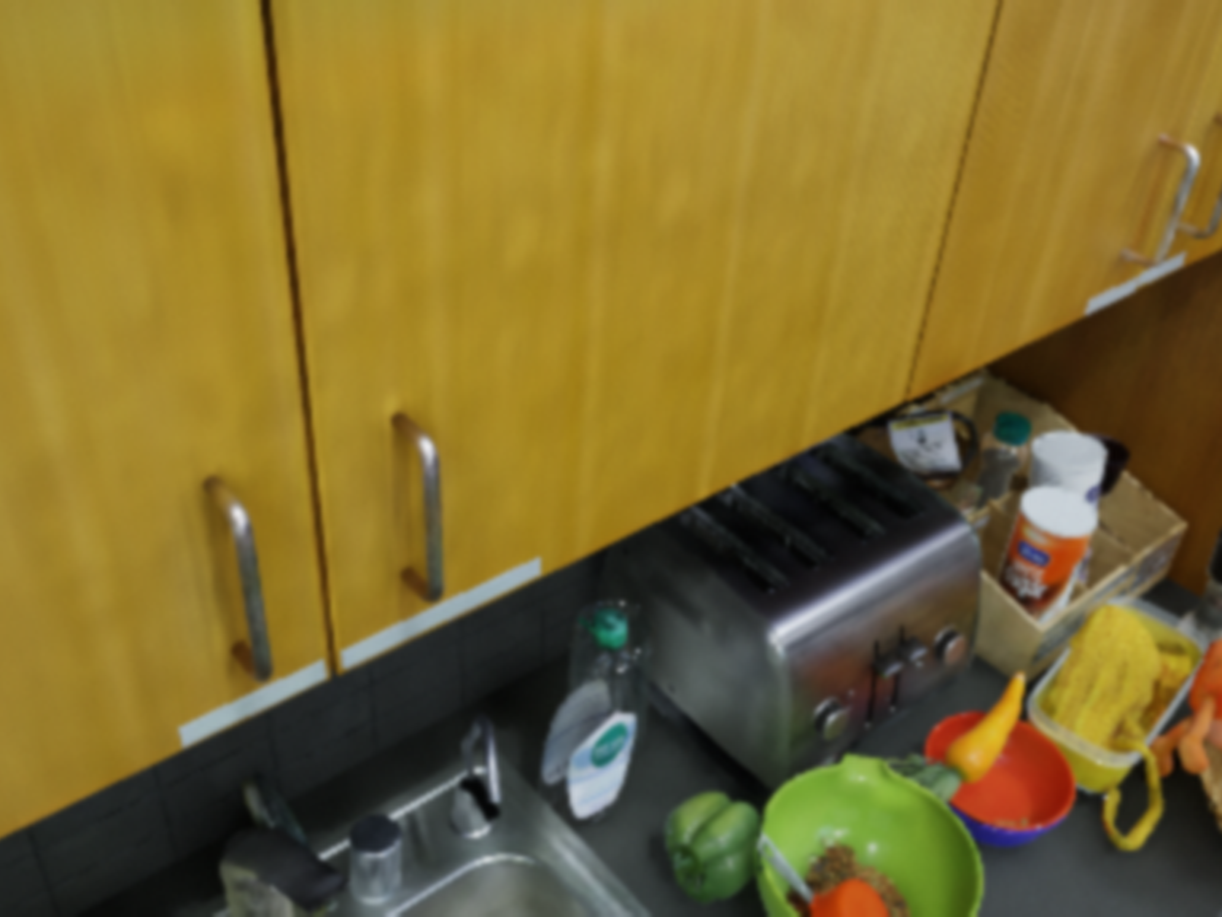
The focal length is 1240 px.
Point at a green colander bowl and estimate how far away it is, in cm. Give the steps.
Position in the image: (918, 851)
Edge pixels: (773, 795), (982, 867)
Apparent size = sqrt((982 - 773)^2 + (867 - 795)^2) = 221 px
Actual size ≈ 18.3 cm
Depth = focal length * actual size / apparent size = 1240 * 18.3 / 221 = 102.7 cm
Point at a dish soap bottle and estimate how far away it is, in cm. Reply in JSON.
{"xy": [587, 727], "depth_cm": 105.7}
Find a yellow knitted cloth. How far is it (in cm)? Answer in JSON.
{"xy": [1115, 689], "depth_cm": 123.5}
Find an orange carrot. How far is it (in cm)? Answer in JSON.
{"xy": [969, 749], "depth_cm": 115.1}
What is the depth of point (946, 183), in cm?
78.9
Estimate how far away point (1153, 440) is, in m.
1.446
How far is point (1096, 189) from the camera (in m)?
0.922
